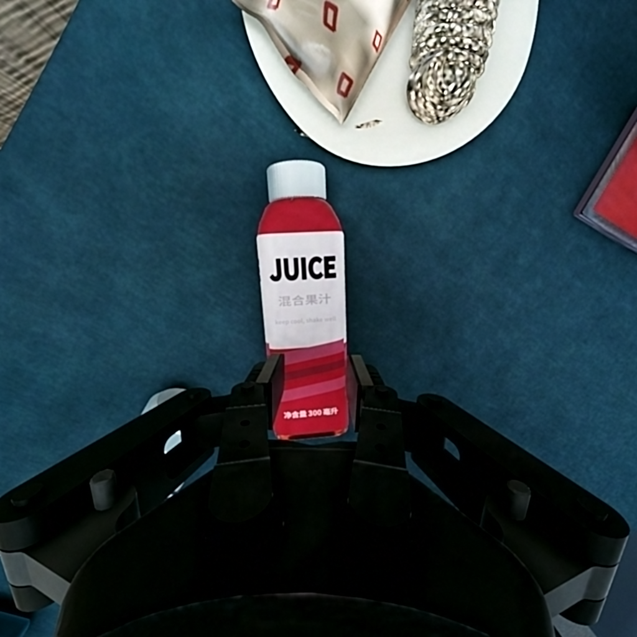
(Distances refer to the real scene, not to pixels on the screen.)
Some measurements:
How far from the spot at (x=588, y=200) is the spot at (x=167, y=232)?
34.3 centimetres
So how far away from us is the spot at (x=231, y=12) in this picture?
20.1 centimetres
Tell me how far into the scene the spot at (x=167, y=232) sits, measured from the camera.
22.7 centimetres
